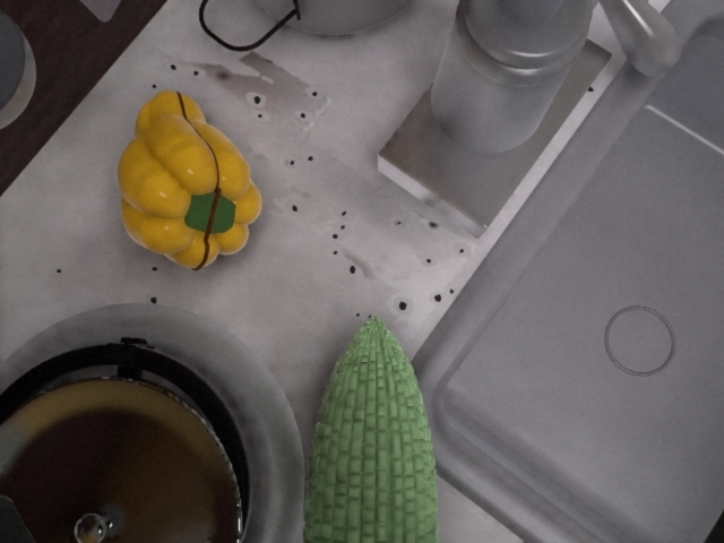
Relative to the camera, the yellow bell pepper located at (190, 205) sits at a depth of 17.0 centimeters.
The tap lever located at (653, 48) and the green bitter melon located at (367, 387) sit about 15.4 centimeters from each other.
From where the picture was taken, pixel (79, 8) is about 19.2 centimeters away.
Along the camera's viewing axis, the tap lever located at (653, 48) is 18.7 centimeters out.
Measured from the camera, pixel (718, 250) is 26.7 centimeters away.
